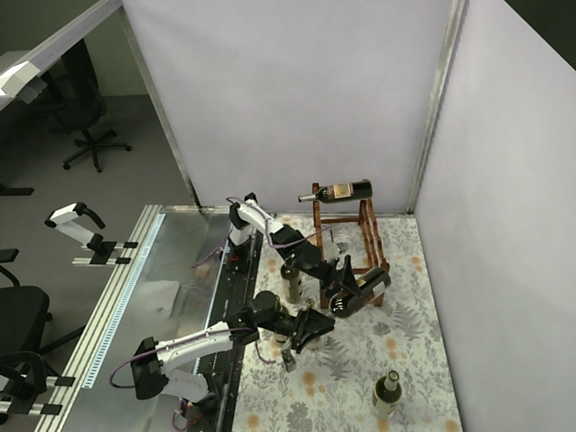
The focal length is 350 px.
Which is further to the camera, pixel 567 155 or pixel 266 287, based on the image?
pixel 266 287

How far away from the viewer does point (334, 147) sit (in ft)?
4.88

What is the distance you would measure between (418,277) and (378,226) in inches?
11.90

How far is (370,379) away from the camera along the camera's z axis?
3.861 ft

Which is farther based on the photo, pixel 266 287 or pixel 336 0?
pixel 266 287

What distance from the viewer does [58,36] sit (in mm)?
885

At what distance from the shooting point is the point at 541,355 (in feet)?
2.27

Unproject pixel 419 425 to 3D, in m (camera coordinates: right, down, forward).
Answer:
(0.404, 0.641, 1.075)

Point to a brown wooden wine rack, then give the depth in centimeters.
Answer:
(363,215), 158.4 centimeters

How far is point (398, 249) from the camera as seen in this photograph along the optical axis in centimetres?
152.3

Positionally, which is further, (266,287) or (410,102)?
(266,287)

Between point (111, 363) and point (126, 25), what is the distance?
1192 millimetres

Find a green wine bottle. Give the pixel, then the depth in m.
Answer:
[378,283], 1.030 m

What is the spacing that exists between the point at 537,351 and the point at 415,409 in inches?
20.90

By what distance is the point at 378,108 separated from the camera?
4.386ft

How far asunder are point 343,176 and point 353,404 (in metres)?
0.92

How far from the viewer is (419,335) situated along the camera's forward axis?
1262 millimetres

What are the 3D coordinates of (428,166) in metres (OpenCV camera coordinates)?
(0.580, -0.203, 1.446)

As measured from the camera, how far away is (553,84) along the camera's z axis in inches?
25.40
